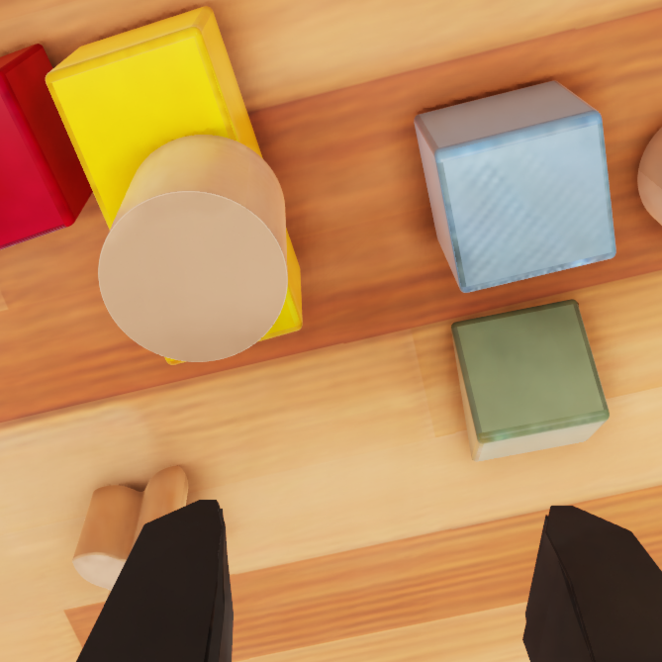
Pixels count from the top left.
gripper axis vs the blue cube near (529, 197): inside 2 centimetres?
No.
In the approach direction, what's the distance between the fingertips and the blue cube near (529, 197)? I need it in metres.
0.059 metres.
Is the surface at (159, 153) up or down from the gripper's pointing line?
Up.
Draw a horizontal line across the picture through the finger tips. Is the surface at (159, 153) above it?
Yes.
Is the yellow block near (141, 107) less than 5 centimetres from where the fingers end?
No.
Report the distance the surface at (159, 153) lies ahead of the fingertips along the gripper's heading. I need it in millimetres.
52 millimetres.
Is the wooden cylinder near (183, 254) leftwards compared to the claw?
Yes.
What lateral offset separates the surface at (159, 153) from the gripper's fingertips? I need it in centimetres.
3.5 centimetres left.
